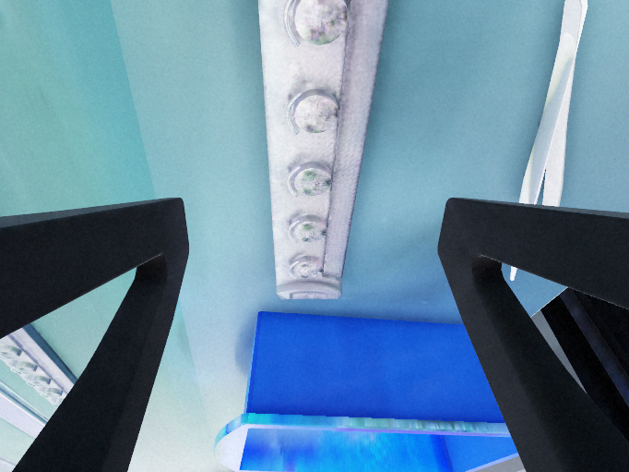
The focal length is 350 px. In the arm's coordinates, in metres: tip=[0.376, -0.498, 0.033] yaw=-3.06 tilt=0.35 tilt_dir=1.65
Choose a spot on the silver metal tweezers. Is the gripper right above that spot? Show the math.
Silver metal tweezers: pixel (556, 138)
Where the gripper would land: (305, 103)
Gap right in the picture ≈ 0.102 m
Gap up in the picture ≈ -0.020 m
Picture right, in the arm's axes = (cos(yaw), sin(yaw)) = (cos(-3.06), sin(-3.06)) = (-0.997, -0.082)
Picture up, in the arm's axes = (-sin(yaw), cos(yaw)) = (0.082, -0.997)
Move = gap right × picture right + gap up × picture up = 0.102 × (-0.997, -0.082) + (-0.020) × (0.082, -0.997) = (-0.103, 0.012) m
Goal = tip + move = (0.376, -0.498) + (-0.103, 0.012) = (0.273, -0.486) m
Length of the move = √((-0.103)² + 0.012²) = 0.104 m
Lined up (within 0.02 m)? 0.104 ≥ 0.02, so no
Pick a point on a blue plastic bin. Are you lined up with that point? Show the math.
Blue plastic bin: pixel (299, 411)
Where the gripper would land: (305, 103)
Gap right in the picture ≈ 0.001 m
Gap up in the picture ≈ -0.173 m
Picture right, in the arm's axes = (cos(yaw), sin(yaw)) = (cos(-3.06), sin(-3.06)) = (-0.997, -0.082)
Picture up, in the arm's axes = (-sin(yaw), cos(yaw)) = (0.082, -0.997)
Move = gap right × picture right + gap up × picture up = 0.001 × (-0.997, -0.082) + (-0.173) × (0.082, -0.997) = (-0.015, 0.172) m
Goal = tip + move = (0.376, -0.498) + (-0.015, 0.172) = (0.361, -0.326) m
Length of the move = √((-0.015)² + 0.172²) = 0.173 m
Lined up (within 0.02 m)? 0.173 ≥ 0.02, so no
